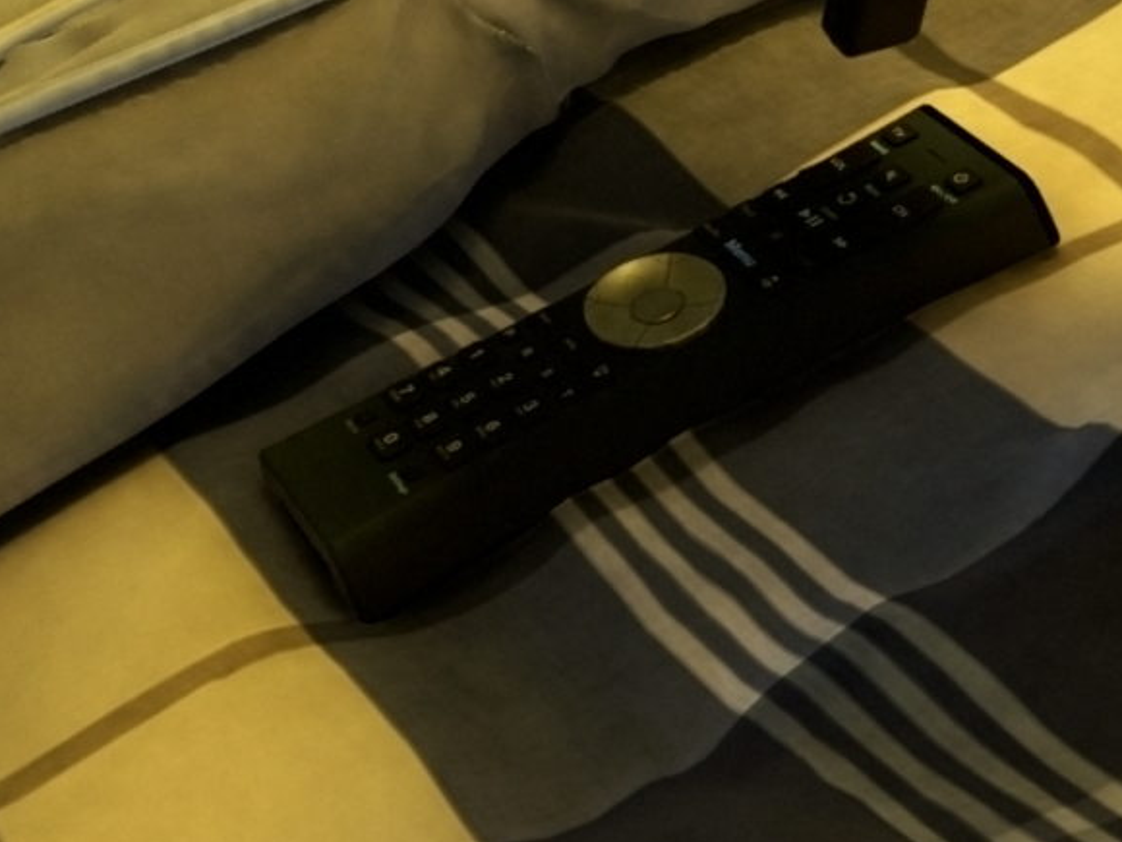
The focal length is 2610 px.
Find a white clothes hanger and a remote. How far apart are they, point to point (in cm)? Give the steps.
White clothes hanger: at (72, 88), depth ≈ 61.9 cm
Remote: at (794, 264), depth ≈ 60.1 cm
Offset in the image plane ≈ 17.5 cm
Depth offset = 61.9 − 60.1 = 1.8 cm
Straight-line distance = √(offset in the image plane² + depth offset²) = √(17.5² + 1.8²) = 17.6 cm
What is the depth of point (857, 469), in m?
0.570
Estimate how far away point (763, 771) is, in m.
0.490
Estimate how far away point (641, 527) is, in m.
0.569
